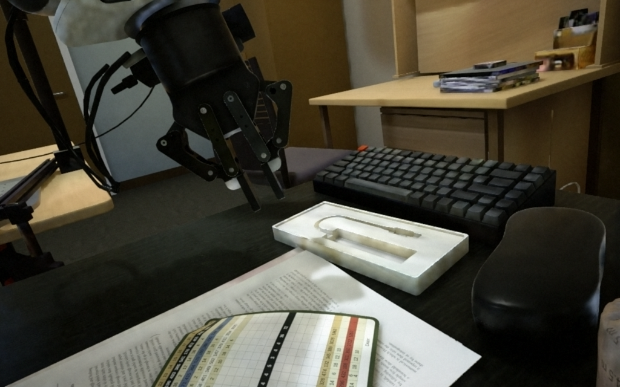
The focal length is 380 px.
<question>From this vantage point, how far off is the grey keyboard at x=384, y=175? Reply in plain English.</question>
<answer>I'd estimate 0.530 metres.</answer>
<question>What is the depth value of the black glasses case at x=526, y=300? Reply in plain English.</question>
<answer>It's about 0.235 metres away.</answer>
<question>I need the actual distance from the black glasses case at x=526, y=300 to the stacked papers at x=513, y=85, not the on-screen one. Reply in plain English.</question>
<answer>They're about 1.172 metres apart.</answer>
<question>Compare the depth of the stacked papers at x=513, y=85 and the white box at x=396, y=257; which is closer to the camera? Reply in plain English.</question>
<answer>Pretty sure it's the white box.</answer>
